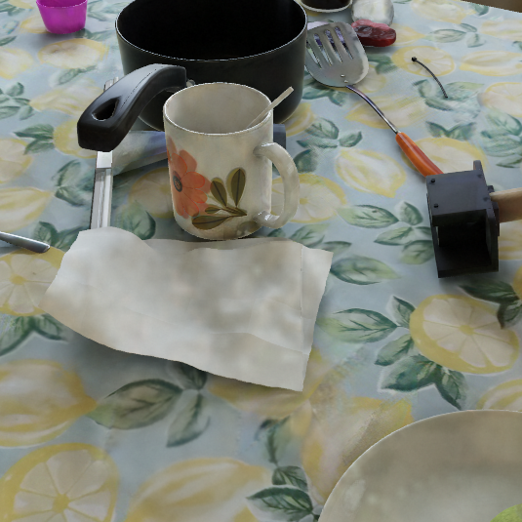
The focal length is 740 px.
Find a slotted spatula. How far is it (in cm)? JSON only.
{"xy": [327, 76], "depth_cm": 80.8}
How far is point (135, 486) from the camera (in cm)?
42.8
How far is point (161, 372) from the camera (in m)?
0.493
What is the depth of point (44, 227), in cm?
60.6
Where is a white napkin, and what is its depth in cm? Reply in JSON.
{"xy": [262, 287], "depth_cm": 53.9}
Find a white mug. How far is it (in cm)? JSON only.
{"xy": [205, 145], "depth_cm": 53.7}
